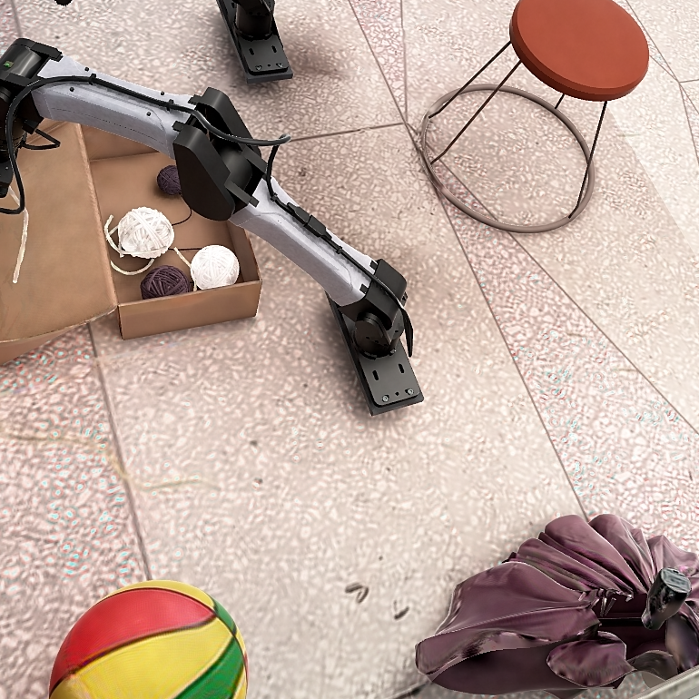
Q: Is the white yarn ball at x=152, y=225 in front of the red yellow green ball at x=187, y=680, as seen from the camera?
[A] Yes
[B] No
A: [B]
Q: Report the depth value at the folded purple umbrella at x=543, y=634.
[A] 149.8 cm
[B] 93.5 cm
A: [B]
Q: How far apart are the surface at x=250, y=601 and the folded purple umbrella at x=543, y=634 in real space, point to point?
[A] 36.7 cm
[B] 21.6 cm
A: [A]
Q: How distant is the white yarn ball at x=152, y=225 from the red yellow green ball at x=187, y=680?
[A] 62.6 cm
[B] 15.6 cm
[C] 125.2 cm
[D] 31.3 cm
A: [A]
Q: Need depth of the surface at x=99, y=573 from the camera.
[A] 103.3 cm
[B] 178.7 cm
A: [A]
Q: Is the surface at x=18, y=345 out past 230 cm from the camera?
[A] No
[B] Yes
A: [A]
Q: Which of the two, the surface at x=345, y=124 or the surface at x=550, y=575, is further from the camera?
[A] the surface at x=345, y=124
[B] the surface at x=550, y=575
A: [A]
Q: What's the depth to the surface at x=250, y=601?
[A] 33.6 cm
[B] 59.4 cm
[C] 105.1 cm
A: [C]
